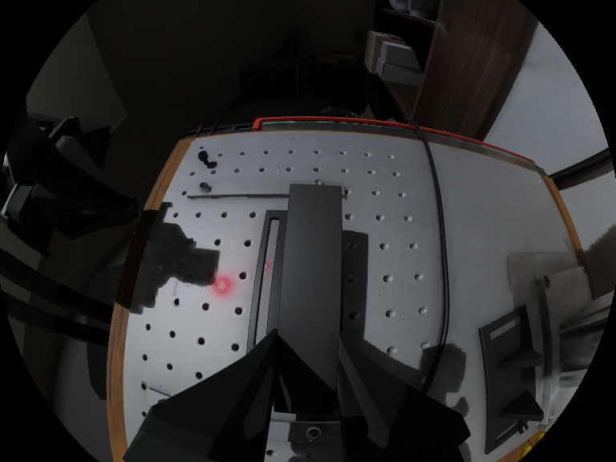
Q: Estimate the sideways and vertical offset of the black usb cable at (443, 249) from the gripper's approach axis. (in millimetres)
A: Move the gripper 104 millimetres to the right and 27 millimetres up.
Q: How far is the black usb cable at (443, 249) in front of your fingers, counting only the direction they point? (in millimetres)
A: 55 millimetres ahead.
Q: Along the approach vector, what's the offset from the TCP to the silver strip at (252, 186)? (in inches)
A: Looks like 3.8 inches.
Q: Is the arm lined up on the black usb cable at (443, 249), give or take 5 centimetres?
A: no
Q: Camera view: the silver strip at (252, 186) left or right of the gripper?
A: Confirmed: left.
